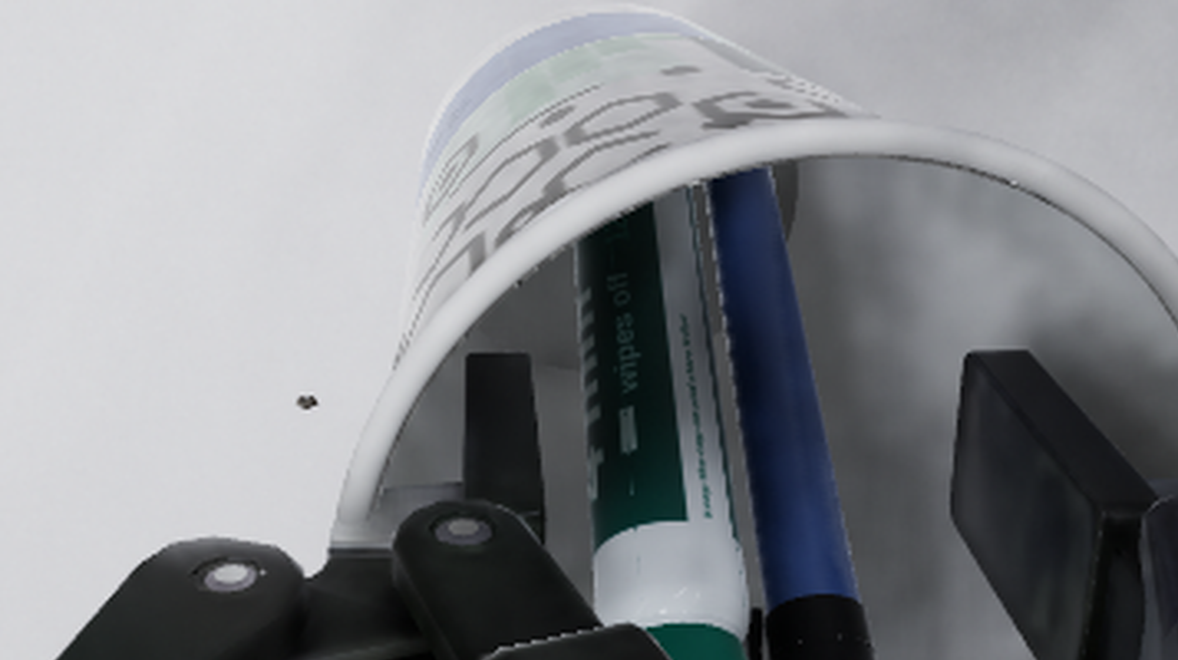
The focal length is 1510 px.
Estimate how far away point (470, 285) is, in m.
0.129
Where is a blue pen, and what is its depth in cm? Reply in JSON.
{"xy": [786, 430], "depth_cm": 18.4}
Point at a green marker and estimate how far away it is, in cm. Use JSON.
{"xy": [648, 536], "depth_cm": 16.6}
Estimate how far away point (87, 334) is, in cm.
34.8
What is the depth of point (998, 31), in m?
0.351
